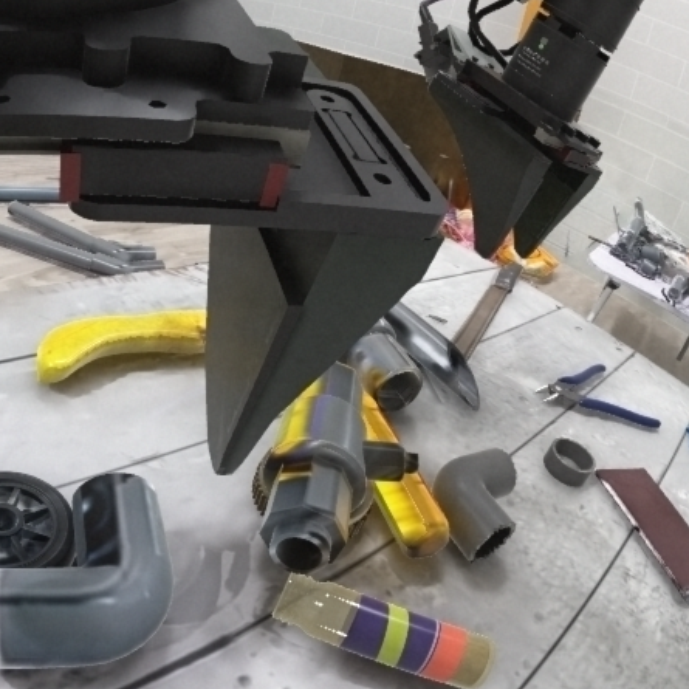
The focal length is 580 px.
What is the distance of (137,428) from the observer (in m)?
0.274

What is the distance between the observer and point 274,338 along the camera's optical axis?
0.339 feet

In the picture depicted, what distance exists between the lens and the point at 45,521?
197 millimetres

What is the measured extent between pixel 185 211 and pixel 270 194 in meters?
0.012

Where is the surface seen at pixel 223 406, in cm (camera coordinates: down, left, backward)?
(1.4, 2.8, -13.1)

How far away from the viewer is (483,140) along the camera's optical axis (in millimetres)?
340

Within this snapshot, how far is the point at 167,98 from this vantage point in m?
0.068

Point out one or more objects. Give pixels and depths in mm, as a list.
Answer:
- grey elbow fitting (118, 534): 178 mm
- grey pvc pipe fitting (457, 494): 266 mm
- striped beige cylinder (342, 617): 195 mm
- grey pipe assembly (325, 479): 208 mm
- folded reddish brown sandpaper (665, 519): 326 mm
- blue handled cutting pliers (586, 375): 465 mm

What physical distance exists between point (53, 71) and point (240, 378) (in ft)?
0.238

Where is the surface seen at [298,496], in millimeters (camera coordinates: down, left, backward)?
(53, 15, -197)

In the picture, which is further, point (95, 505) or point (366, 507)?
point (366, 507)

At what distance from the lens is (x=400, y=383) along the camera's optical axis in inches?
13.96

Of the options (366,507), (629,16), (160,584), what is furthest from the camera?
(629,16)

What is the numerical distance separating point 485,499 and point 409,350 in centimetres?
16.2

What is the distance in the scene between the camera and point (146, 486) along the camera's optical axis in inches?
8.01

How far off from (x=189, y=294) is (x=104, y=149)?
34.8 centimetres

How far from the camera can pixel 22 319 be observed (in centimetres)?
31.6

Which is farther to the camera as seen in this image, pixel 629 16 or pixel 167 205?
pixel 629 16
